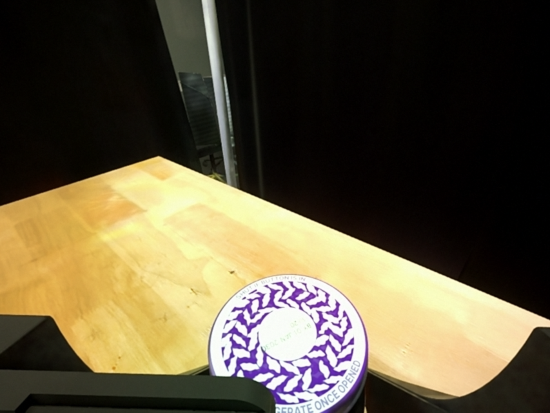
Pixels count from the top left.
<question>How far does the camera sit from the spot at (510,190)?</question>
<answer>Estimated at 18.5 in.</answer>
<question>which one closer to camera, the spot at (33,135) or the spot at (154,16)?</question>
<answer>The spot at (33,135) is closest.</answer>
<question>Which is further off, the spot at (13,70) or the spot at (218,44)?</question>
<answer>The spot at (218,44) is the more distant one.</answer>
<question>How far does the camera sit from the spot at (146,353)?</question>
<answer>9.9 in, roughly.</answer>
